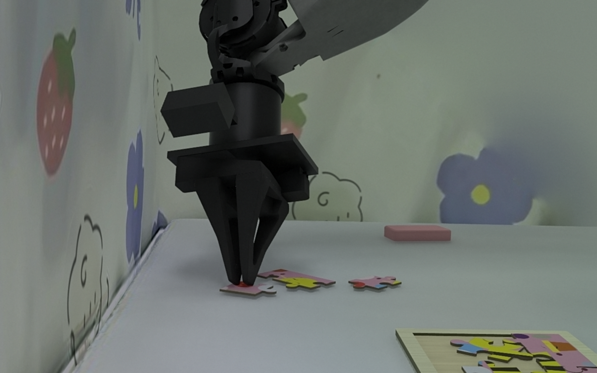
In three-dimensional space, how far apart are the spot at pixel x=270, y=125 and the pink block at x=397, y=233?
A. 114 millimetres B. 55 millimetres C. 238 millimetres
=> C
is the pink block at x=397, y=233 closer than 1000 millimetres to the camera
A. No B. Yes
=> B
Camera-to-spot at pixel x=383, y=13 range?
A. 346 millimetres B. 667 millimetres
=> B
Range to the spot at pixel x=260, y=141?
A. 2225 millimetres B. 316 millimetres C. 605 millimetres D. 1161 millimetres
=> C
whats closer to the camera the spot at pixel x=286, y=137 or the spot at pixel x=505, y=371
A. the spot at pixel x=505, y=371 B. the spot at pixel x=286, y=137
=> A
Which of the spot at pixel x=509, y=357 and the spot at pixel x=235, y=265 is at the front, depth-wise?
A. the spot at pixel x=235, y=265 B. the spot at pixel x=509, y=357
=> B
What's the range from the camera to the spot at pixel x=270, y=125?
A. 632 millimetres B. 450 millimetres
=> A
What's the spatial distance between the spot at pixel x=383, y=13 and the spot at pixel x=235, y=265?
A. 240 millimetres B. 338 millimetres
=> A
